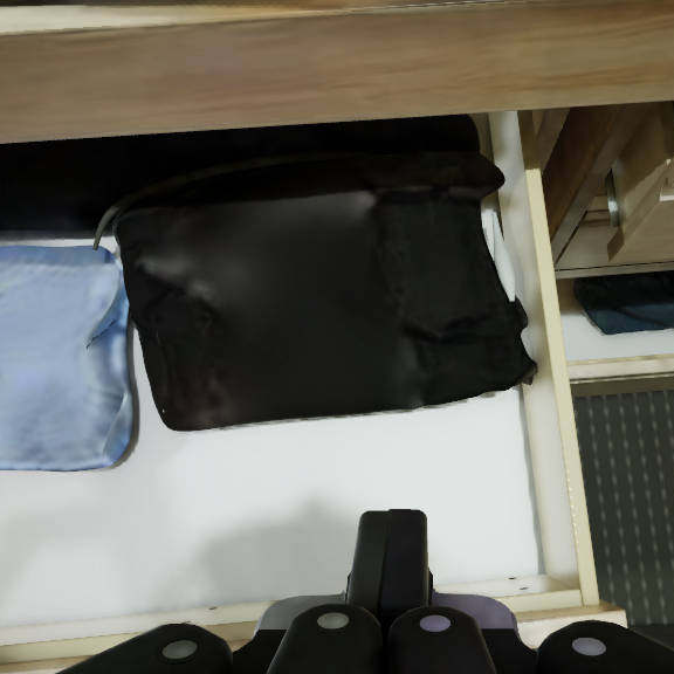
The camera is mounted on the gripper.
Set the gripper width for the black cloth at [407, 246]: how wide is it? Probably around 0.227 m.
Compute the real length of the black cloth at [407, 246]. About 0.323 m.
